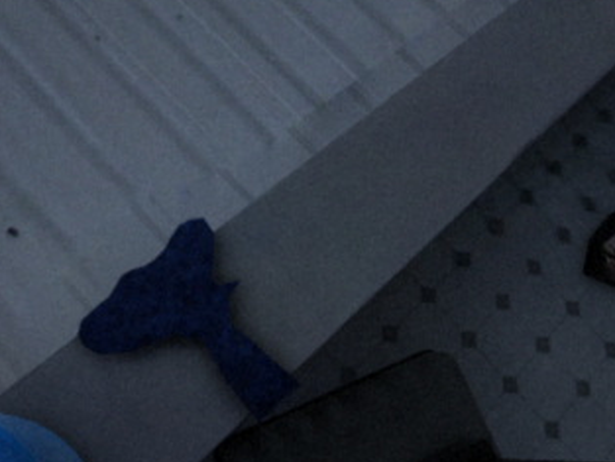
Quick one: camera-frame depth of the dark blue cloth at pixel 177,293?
34.3 centimetres
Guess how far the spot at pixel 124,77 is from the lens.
148.7 centimetres
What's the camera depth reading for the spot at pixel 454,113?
45.3 centimetres
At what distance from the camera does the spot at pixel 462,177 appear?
43.3 centimetres
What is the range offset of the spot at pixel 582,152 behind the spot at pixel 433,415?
56.6 centimetres
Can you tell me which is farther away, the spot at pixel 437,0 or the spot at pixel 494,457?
the spot at pixel 437,0
